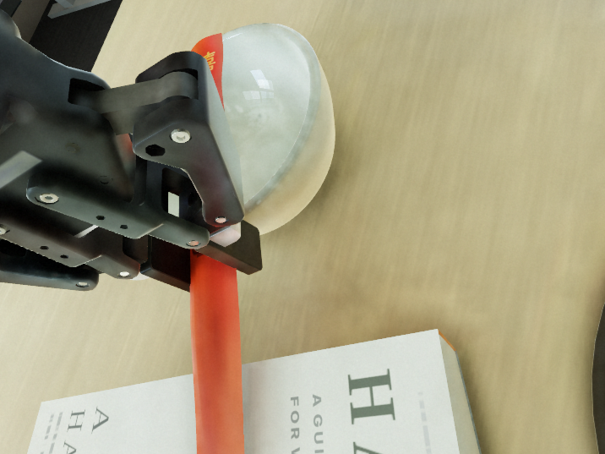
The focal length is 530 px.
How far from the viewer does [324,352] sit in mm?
212

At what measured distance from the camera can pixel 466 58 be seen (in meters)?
0.292

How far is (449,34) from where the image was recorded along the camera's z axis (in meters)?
0.303

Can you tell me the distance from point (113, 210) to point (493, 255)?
0.550 ft

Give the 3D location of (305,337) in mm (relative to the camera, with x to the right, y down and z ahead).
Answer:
(1, 58, 282)

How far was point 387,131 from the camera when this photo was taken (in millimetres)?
302

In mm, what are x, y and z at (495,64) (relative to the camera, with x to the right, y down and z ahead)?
(99, -84, 281)

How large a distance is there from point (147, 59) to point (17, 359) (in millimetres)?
281

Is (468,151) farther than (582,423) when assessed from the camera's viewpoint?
Yes

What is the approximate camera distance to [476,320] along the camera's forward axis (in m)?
0.240

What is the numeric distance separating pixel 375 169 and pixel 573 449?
156 millimetres

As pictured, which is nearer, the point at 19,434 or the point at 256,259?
the point at 256,259

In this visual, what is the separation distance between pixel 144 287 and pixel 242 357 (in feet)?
0.342

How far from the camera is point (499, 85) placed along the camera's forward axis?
275mm

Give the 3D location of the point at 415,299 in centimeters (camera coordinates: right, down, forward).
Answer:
(5.2, 3.4, 25.8)

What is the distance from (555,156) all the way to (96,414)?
0.247 m

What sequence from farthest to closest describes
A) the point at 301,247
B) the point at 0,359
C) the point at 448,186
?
the point at 0,359 > the point at 301,247 > the point at 448,186

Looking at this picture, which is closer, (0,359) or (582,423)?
(582,423)

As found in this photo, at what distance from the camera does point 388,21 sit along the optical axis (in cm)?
33.2

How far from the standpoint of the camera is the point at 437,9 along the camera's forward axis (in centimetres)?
31.5

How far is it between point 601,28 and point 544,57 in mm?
26

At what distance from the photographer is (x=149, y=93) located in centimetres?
14.4

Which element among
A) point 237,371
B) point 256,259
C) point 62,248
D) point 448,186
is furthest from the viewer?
point 448,186
